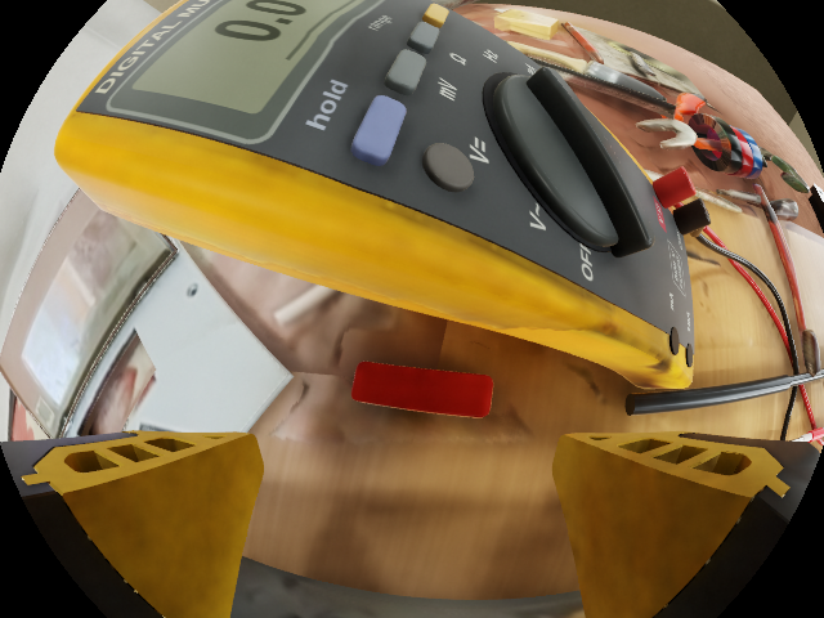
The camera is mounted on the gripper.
### Which ways, and how much each, should the gripper shift so its fingertips land on the spot at <179, 359> in cm?
Left: 13 centimeters, up: 0 centimeters, forward: 6 centimeters.

### Side offset from my fingertips to the spot at <227, 321> in cm?
Left: 10 centimeters.

### How far must I push the gripper forward so the fingertips line up with the small red block at <422, 385> in cm?
4 centimeters.

### Give me the depth of the spot at <102, 353>. Give it in cm.
14 centimeters.

### remaining end effector advance to the spot at <227, 321> in cm?
7 centimeters.

### What side-to-side motion aligns the claw with the spot at <102, 353> in cm?
Left: 23 centimeters.

### Vertical misalignment, gripper frame, to the spot at <227, 321>: how much and which way in cm?
Up: 2 centimeters.

